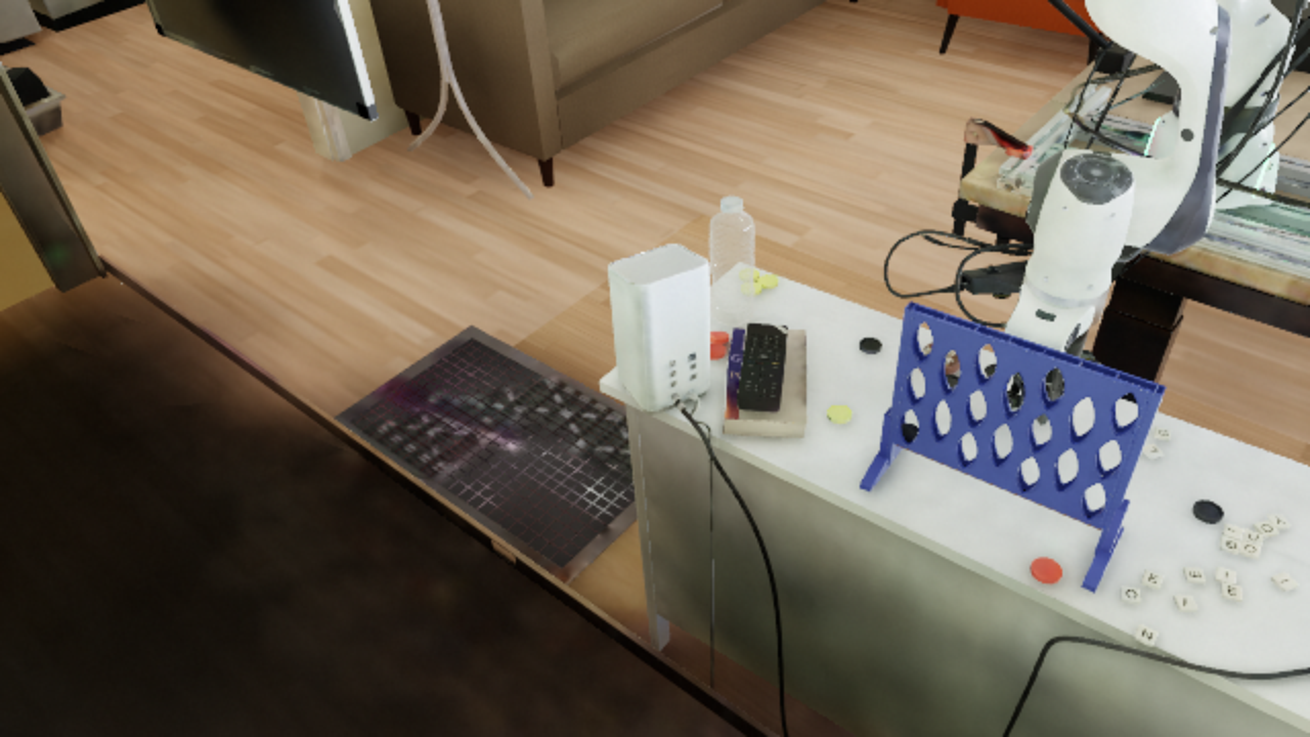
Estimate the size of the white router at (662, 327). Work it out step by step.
True size ~ 21.4 cm
Opposite edges: (656, 247), (670, 409)
Size in pixels = sqrt((670 - 656)**2 + (409 - 247)**2) = 163 px
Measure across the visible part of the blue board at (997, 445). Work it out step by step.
True size ~ 26.1 cm
Opposite edges: (888, 409), (1127, 488)
Size in pixels = sqrt((1127 - 888)**2 + (488 - 409)**2) = 252 px
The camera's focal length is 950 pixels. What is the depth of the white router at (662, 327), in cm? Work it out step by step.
Distance from the camera = focal length * true size / size in pixels = 950 * 21.4 / 163 = 124.7 cm
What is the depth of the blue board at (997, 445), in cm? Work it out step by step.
Distance from the camera = focal length * true size / size in pixels = 950 * 26.1 / 252 = 98.4 cm
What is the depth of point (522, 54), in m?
2.710
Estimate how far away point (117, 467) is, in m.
2.153
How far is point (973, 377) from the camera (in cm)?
100.3
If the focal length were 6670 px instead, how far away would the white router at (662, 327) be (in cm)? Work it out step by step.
Distance from the camera = focal length * true size / size in pixels = 6670 * 21.4 / 163 = 875.7 cm
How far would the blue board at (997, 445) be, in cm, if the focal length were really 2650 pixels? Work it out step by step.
Distance from the camera = focal length * true size / size in pixels = 2650 * 26.1 / 252 = 274.5 cm
